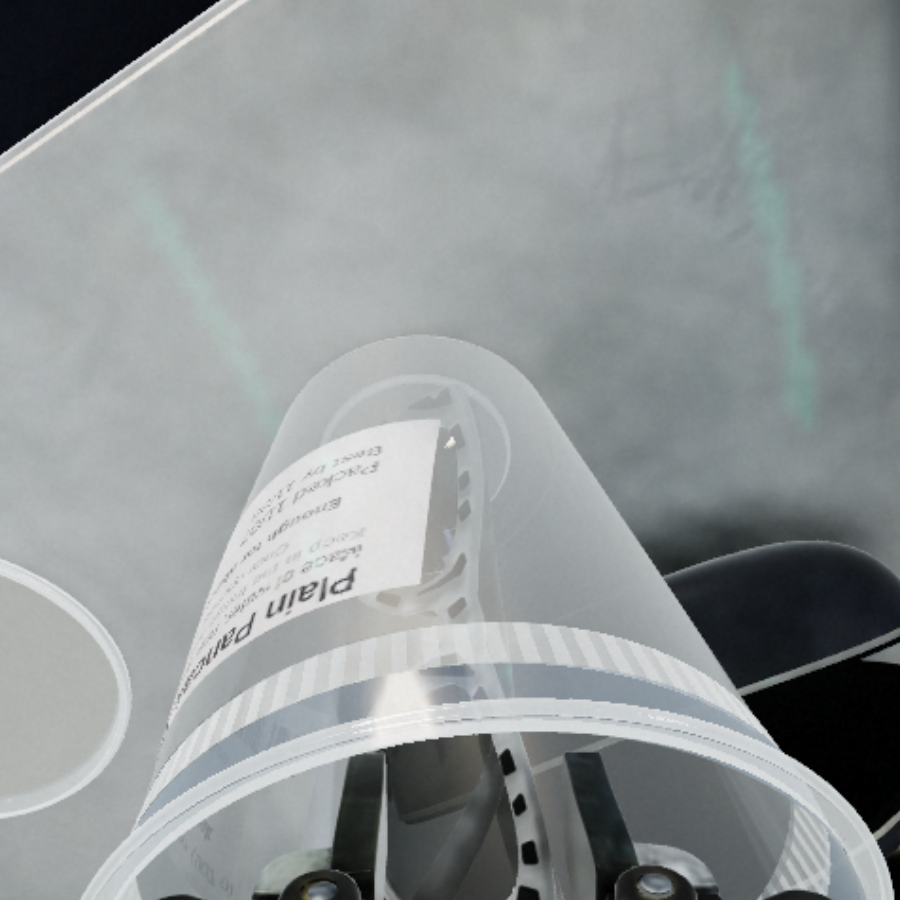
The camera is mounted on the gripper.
In this image, the spot at pixel (193, 276) sits on the gripper's left.
The along-axis distance from the fingertips to the spot at pixel (193, 276) works out to 5.1 centimetres.
